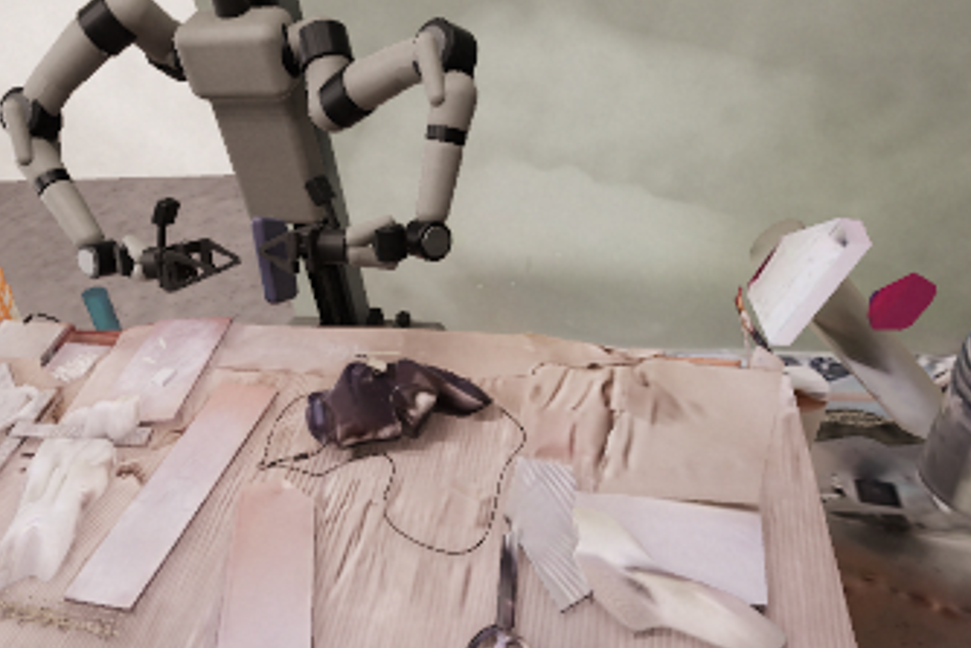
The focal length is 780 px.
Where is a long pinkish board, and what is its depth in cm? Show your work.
Location: (202, 466)
Edges: (95, 606), (258, 386)
Apparent span = √((258 − 95)² + (606 − 386)²) = 274 px
True span ≈ 44.6 cm
Depth = focal length × true span / apparent span = 780 × 44.6 / 274 = 127.0 cm
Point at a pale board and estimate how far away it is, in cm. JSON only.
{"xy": [736, 562], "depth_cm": 100.1}
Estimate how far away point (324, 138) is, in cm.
167.1
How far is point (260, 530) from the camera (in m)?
1.115
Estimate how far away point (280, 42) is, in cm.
133.0
